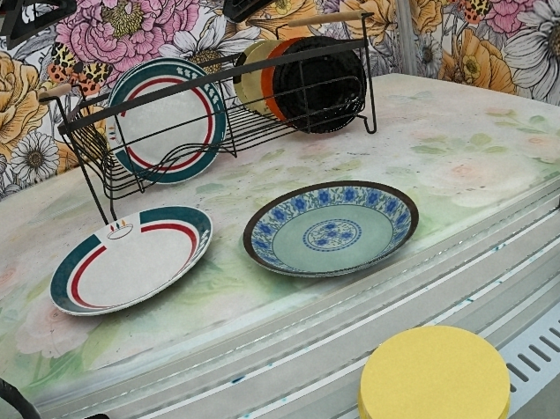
Please tell me the depth of the white plate @ (x=164, y=253) as seen from the camera. I need it in centimeters. Return JSON. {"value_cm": 37.2}
Which is the closer of the two, the spot at pixel (x=502, y=397) or the blue patterned plate @ (x=377, y=229)? Return JSON. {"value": "spot at pixel (x=502, y=397)"}
So which is further, the black wire dish rack @ (x=349, y=16) or the spot at pixel (x=309, y=349)? Return JSON. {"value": "black wire dish rack @ (x=349, y=16)"}
Could you estimate how far the spot at pixel (x=131, y=204) is from the camera in centimeters? Return JSON. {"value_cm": 52.7}
What's the as-the-crow-flies distance from the black wire dish rack @ (x=349, y=16) to the blue patterned plate @ (x=377, y=229) in centimeters? Return JSON. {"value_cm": 38.1}
If you measured from the camera, would the spot at pixel (x=183, y=107) or the spot at pixel (x=373, y=237) be closer? Return JSON. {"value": "spot at pixel (x=373, y=237)"}
What's the depth of the spot at pixel (x=408, y=94) in this frame in centimeters? Return JSON. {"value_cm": 76.8}
what is distance of the spot at pixel (x=386, y=387) to the camera
I need it in centimeters. Return JSON. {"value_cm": 16.1}
